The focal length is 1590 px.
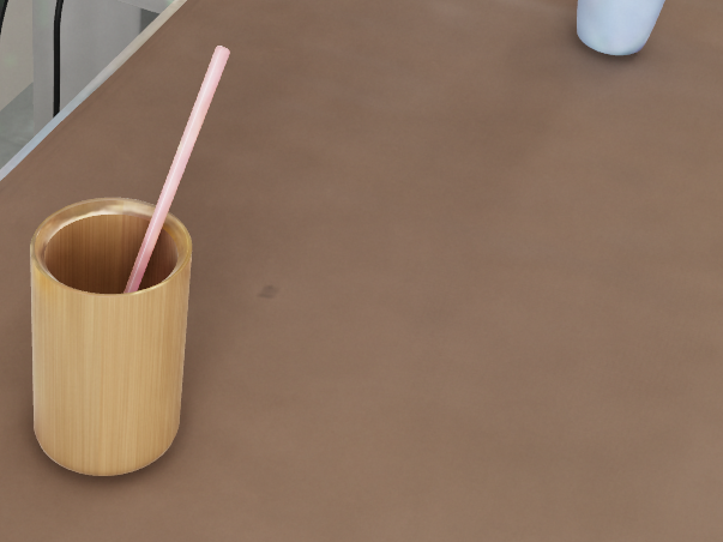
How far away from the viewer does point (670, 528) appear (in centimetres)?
88.1

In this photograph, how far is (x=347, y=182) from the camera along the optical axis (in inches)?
43.39

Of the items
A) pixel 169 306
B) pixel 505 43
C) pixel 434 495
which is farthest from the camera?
pixel 505 43

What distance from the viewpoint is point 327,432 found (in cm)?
90.8

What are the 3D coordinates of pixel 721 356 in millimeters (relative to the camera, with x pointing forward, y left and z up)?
(1002, -226, -54)

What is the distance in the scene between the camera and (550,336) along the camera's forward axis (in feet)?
3.28

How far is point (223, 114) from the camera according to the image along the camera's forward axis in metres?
1.15

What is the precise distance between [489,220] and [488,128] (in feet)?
0.37

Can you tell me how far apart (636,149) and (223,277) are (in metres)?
0.35

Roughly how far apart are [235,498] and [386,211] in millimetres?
287

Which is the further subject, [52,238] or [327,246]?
[327,246]

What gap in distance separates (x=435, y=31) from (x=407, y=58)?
0.169 ft

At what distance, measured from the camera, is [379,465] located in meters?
0.89

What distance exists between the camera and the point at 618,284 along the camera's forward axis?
1048mm

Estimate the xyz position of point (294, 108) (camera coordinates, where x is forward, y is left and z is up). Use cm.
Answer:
(116.8, 4.9, 11.9)

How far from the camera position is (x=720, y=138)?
1.20 metres

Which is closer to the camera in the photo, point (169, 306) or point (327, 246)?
point (169, 306)
